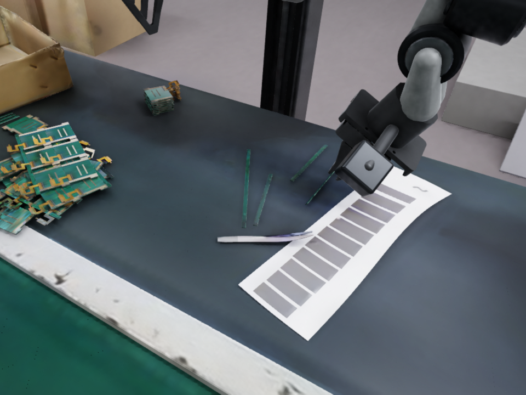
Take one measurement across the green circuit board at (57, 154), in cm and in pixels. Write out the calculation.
True span: about 10.1 cm
Endpoints: (12, 168), (82, 147)
Span in pixels = sqrt((82 - 12)^2 + (168 - 147)^2) = 73 px
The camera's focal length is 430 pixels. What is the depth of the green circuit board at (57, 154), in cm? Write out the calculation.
Depth = focal length * true span / span in pixels = 430 * 10.1 / 73 = 59.5 cm
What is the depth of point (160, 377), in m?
0.41
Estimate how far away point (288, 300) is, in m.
0.46
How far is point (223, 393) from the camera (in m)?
0.39
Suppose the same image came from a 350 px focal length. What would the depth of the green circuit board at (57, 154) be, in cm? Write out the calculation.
Depth = focal length * true span / span in pixels = 350 * 10.1 / 73 = 48.4 cm
